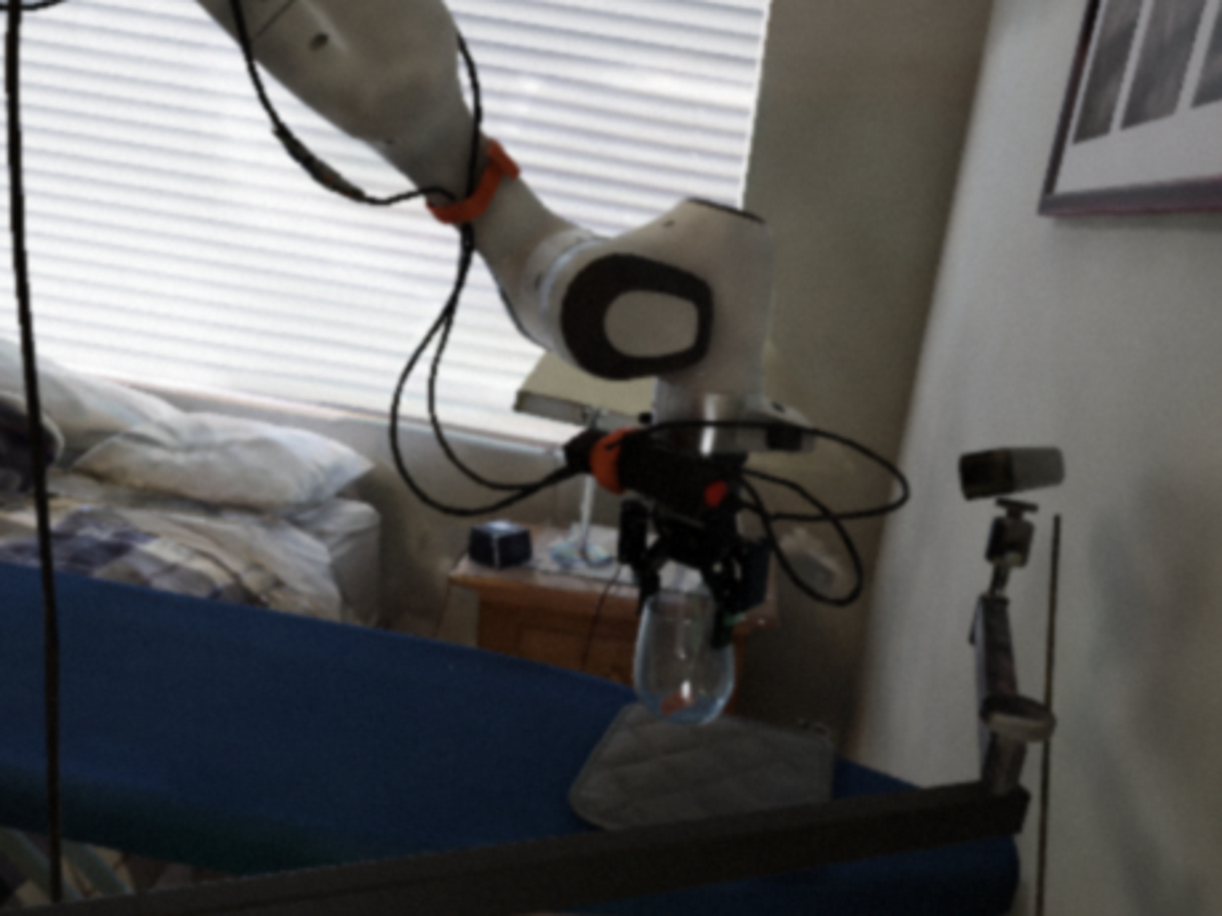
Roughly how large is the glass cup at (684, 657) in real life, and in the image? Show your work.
Real size ≈ 12.5 cm
Endpoints: (684, 588), (684, 726)
Size in pixels = 726 - 588 = 138 px
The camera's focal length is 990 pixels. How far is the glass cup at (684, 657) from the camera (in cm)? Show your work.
Distance = focal length · real size / size in pixels = 990 · 12.5 / 138 = 89.7 cm
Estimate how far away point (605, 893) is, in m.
0.419
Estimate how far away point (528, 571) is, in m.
1.981
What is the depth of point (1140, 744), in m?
0.633
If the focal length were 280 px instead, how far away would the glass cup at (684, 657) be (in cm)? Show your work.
Distance = focal length · real size / size in pixels = 280 · 12.5 / 138 = 25.4 cm
